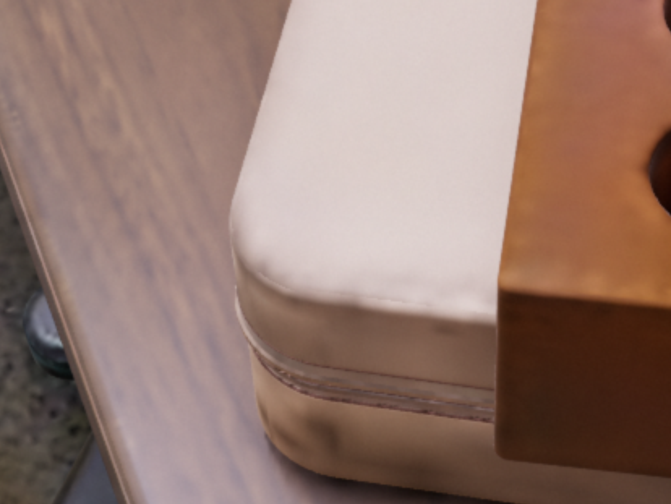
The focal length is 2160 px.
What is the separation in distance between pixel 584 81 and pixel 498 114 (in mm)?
49

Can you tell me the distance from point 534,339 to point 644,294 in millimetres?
16

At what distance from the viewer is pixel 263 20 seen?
0.412 meters

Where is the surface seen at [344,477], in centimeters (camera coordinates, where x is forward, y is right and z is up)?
(34.5, 0.1, -3.6)

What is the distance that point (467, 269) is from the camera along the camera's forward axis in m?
0.309

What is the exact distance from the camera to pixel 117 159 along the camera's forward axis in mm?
392

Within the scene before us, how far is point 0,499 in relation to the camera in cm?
136.9

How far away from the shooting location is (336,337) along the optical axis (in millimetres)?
315

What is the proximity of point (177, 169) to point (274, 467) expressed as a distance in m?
0.066

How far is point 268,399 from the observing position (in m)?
0.340

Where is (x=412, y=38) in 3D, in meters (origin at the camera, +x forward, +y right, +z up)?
(0.336, 0.012, 0.033)

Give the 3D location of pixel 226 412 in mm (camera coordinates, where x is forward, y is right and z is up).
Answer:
(357, -18, -26)

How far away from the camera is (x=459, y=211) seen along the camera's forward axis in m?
0.315

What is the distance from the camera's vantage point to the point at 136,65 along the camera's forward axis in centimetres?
40.6

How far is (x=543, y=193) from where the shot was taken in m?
0.267
